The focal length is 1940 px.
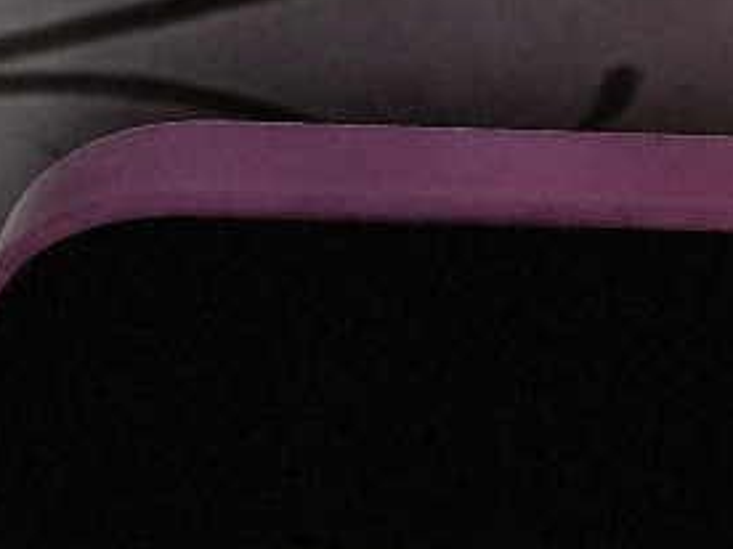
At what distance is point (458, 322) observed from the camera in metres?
0.093

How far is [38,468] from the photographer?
101 mm

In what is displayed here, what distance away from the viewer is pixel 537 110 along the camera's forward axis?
0.373 feet

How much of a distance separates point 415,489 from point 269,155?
1.9 centimetres

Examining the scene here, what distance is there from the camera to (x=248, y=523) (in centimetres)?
10.2

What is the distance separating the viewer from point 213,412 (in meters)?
0.098

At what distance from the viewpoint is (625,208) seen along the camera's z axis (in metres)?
0.089

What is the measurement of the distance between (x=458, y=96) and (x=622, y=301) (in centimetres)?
2.6

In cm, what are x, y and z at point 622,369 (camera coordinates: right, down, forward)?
(1.2, 0.5, 9.4)

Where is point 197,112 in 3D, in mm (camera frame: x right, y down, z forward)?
(-10, -9, 114)

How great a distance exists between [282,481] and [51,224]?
0.018 metres

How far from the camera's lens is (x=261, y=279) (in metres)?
0.093

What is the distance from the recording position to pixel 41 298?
9.5 centimetres

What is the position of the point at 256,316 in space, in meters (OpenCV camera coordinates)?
(-0.005, 0.002, 0.094)

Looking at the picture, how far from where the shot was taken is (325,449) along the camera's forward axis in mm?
99

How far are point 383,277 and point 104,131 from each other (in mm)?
29

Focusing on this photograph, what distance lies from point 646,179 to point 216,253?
0.021m
